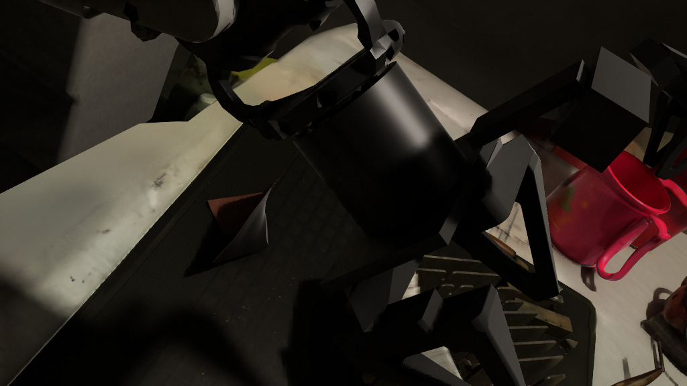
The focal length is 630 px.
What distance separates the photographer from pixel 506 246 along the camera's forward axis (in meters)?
0.659

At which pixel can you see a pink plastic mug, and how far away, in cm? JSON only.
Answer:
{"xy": [594, 206], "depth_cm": 69.1}

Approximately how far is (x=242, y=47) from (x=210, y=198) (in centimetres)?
29.4

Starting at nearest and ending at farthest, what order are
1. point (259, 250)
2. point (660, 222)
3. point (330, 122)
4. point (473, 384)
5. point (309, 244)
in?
point (330, 122), point (473, 384), point (259, 250), point (309, 244), point (660, 222)

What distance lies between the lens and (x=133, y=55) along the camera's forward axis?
2.024ft

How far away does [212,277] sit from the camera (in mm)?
485

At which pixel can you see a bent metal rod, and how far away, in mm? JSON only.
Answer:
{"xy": [637, 380], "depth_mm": 588}

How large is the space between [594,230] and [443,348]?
1.150ft

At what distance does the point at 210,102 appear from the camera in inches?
54.10

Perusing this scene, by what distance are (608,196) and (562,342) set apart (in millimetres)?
175

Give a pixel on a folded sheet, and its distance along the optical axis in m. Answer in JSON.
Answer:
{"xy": [246, 212], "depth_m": 0.543}

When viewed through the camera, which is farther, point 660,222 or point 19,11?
point 660,222

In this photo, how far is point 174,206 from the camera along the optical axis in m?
0.513

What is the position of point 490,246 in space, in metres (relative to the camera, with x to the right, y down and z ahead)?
(0.080, 0.030, 0.343)

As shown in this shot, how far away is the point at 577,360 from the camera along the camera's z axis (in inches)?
24.21

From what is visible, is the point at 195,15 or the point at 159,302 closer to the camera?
the point at 195,15

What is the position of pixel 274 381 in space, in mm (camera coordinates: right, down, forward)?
(-49, 136, 451)

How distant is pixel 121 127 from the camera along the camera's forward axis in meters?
0.707

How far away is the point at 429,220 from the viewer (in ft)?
0.802

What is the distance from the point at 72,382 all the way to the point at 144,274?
0.095 m
